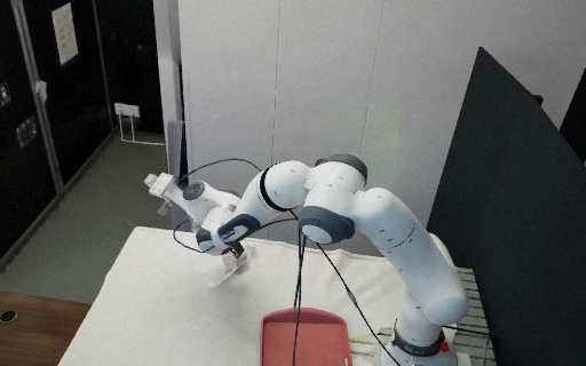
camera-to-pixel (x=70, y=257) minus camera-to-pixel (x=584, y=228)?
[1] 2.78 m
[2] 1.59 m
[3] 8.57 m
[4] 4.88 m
[2] 1.59 m

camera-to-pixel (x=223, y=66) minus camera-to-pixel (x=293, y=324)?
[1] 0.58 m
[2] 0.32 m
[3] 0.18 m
[1] 0.58 m

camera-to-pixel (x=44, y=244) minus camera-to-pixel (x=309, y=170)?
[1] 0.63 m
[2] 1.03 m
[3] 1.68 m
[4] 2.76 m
[3] 1.68 m

